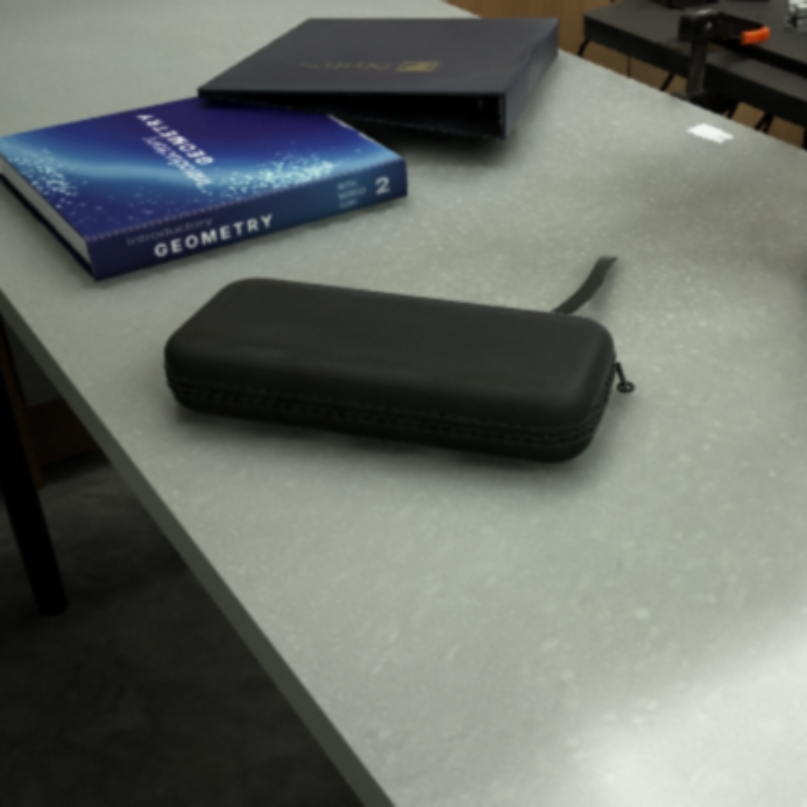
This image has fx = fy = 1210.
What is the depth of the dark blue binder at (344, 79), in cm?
101.1
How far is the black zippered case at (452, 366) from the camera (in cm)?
63.6
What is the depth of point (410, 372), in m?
0.614
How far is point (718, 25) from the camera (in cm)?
108.8
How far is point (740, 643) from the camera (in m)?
0.519
